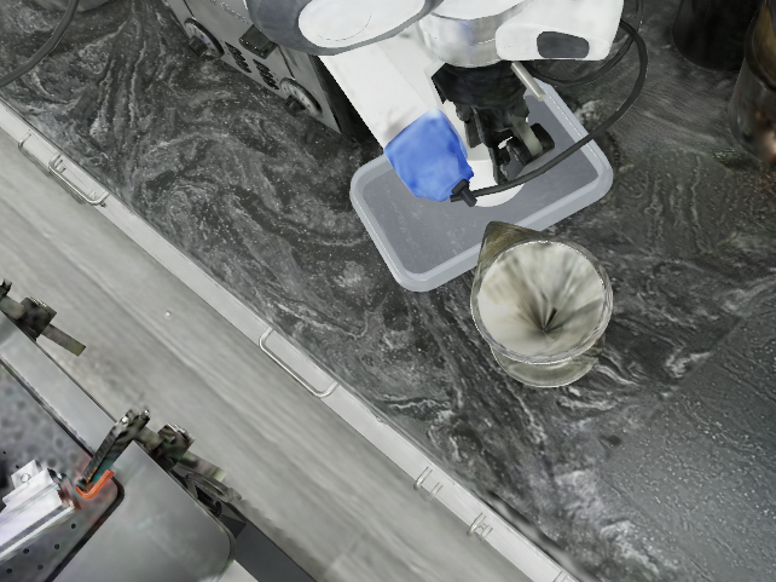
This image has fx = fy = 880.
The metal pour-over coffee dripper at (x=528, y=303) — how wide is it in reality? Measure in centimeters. 11.0 centimetres.
